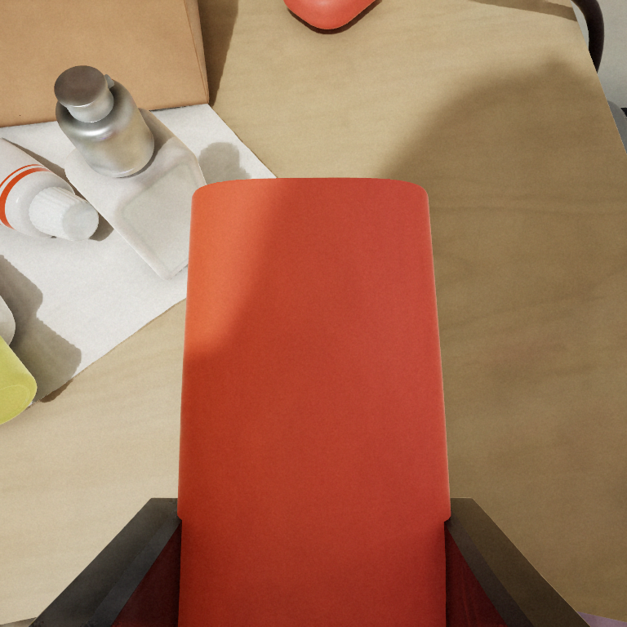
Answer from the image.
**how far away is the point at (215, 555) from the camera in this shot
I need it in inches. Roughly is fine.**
Maybe 2 inches.

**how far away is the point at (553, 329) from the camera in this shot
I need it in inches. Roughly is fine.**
Maybe 7 inches.

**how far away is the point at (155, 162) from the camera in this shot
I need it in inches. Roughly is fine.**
Maybe 5 inches.

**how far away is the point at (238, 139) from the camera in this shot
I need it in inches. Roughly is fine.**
Maybe 7 inches.

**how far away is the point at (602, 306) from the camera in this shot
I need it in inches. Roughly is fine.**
Maybe 7 inches.

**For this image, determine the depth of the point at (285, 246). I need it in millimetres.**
Roughly 65 millimetres from the viewpoint.

